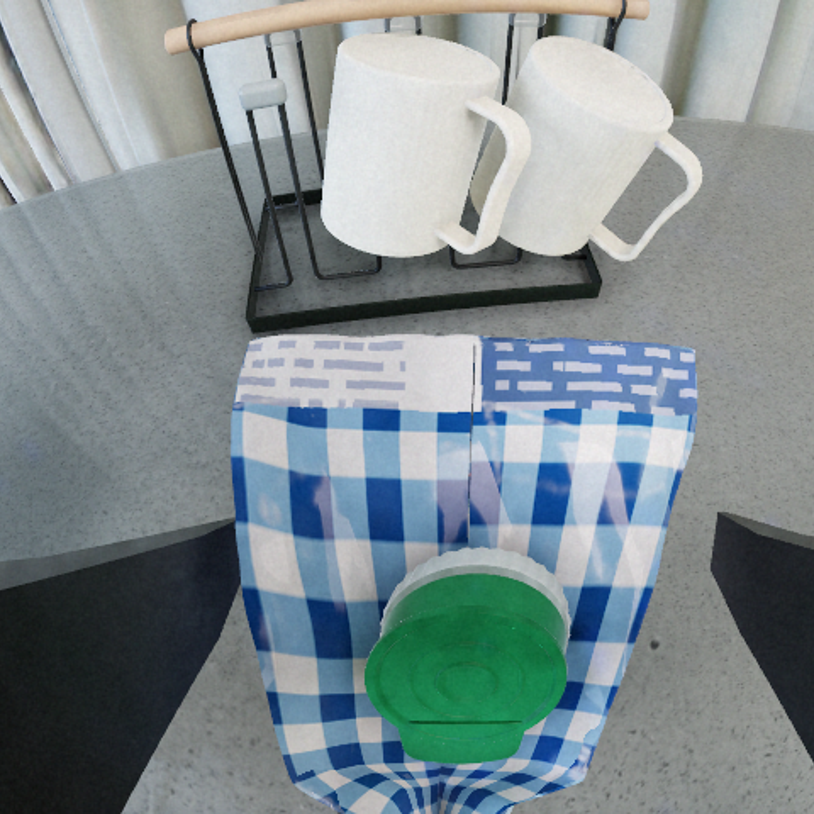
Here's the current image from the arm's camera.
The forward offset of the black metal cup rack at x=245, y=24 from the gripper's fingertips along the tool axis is 15.8 centimeters.
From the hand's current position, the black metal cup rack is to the left.
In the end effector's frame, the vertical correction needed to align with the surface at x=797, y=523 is 6.7 centimeters down.
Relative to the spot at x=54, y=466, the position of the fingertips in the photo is lower.
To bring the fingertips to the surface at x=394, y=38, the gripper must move 4.2 centimeters to the left, 19.4 centimeters up and 19.0 centimeters forward.
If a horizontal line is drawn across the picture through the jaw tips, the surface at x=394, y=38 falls above it.
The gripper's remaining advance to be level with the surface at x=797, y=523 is 17.8 centimeters.
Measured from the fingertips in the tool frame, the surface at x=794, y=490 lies 18.6 centimeters to the right, 5.1 centimeters down and 19.1 centimeters forward.
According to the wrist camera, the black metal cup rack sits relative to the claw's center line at 19.4 centimeters up.
